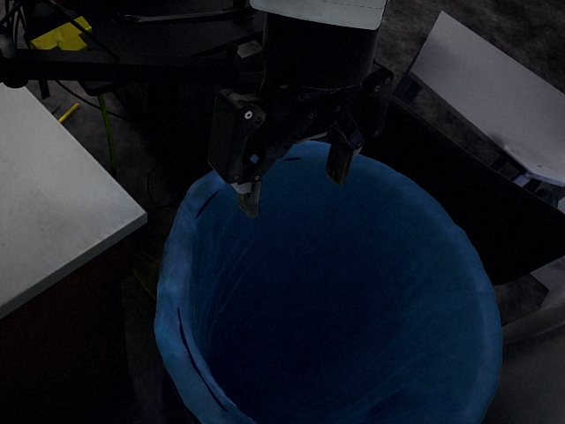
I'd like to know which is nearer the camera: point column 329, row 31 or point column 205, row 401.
point column 329, row 31
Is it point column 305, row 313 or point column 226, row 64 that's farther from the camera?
point column 305, row 313
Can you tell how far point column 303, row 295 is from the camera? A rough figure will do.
113 centimeters
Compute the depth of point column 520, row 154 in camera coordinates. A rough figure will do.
154 centimeters
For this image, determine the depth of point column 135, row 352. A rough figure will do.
135 centimeters
